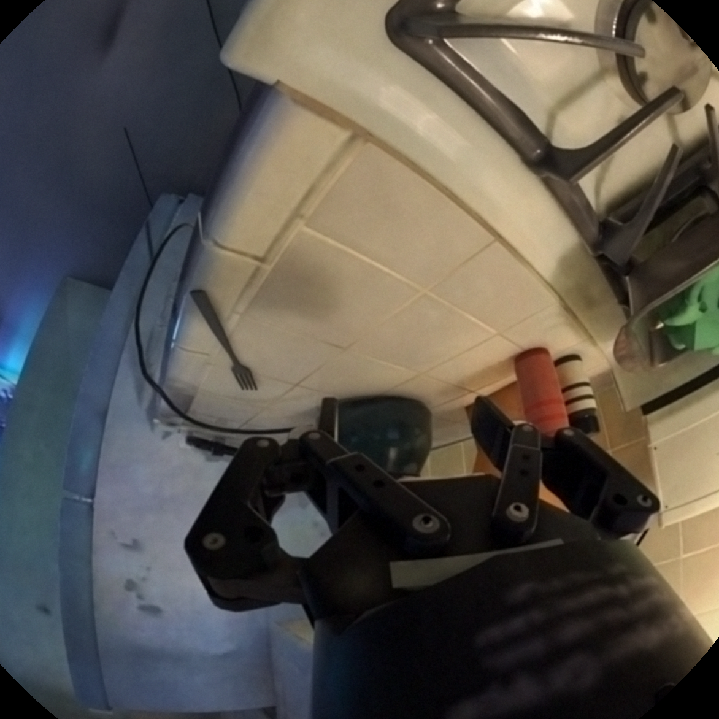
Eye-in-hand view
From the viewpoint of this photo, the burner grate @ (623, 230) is 16cm away.
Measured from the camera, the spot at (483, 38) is 9cm away.
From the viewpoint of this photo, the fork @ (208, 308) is 24cm away.
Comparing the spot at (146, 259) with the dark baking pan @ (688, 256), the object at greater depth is the spot at (146, 259).
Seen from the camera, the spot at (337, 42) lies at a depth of 9cm.
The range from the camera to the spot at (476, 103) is 11cm.
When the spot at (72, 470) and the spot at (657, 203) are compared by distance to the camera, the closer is the spot at (657, 203).
